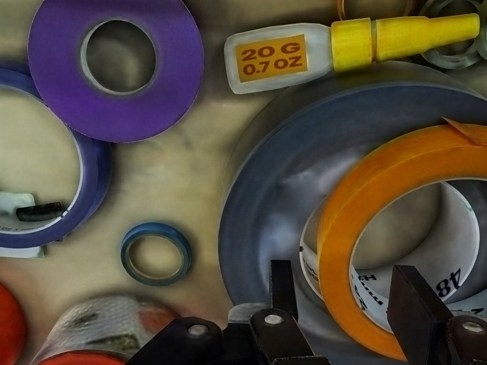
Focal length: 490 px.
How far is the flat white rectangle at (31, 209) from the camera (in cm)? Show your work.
Real size ≈ 1.6 cm
Edges: (31, 221), (32, 193)
Size in pixels = sqrt((32 - 31)^2 + (221 - 193)^2) = 28 px
Depth = focal length * real size / size in pixels = 490 * 1.6 / 28 = 28.0 cm
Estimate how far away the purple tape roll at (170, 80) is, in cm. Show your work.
Real size ≈ 7.1 cm
Edges: (30, 71), (203, 71)
Size in pixels = 203 - 30 = 173 px
Depth = focal length * real size / size in pixels = 490 * 7.1 / 173 = 20.1 cm
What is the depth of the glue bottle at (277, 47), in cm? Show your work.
Real size ≈ 2.7 cm
Edges: (275, 26), (283, 87)
Size in pixels = sqrt((283 - 275)^2 + (87 - 26)^2) = 62 px
Depth = focal length * real size / size in pixels = 490 * 2.7 / 62 = 21.3 cm
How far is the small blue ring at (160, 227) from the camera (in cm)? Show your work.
Real size ≈ 3.9 cm
Edges: (120, 249), (191, 259)
Size in pixels = sqrt((191 - 120)^2 + (259 - 249)^2) = 72 px
Depth = focal length * real size / size in pixels = 490 * 3.9 / 72 = 26.5 cm
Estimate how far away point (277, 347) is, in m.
0.108
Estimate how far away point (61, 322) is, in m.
0.276
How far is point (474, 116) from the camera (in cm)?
18.9
